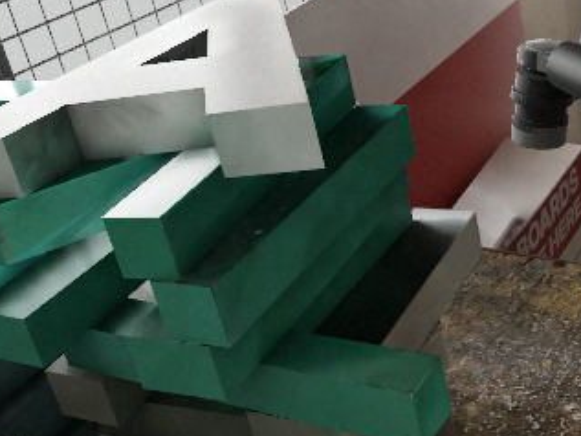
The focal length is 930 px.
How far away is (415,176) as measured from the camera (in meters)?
2.065

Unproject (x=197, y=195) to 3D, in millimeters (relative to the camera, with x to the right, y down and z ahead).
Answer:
(-67, -17, 676)

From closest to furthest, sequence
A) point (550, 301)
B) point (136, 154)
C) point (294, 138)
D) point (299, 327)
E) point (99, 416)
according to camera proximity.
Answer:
1. point (294, 138)
2. point (136, 154)
3. point (299, 327)
4. point (99, 416)
5. point (550, 301)

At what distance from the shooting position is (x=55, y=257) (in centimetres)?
86.5

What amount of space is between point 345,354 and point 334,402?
3.6 cm

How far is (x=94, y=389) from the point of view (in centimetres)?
86.4

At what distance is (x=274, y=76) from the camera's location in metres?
0.693

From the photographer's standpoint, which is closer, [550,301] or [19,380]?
[19,380]

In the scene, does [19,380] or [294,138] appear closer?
[294,138]

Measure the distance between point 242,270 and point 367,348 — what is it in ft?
0.385

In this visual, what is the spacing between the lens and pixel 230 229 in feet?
2.342

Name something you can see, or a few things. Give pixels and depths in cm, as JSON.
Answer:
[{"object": "white letter", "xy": [237, 87], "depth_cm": 68.9}]

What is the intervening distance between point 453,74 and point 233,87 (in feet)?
5.113

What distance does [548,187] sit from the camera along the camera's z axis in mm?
2084

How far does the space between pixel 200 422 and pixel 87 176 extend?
268 millimetres

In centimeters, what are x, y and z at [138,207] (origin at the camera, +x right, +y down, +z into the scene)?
(-10.7, -0.8, 66.3)

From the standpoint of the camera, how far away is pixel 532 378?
95.4 cm

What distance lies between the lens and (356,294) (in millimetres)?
877
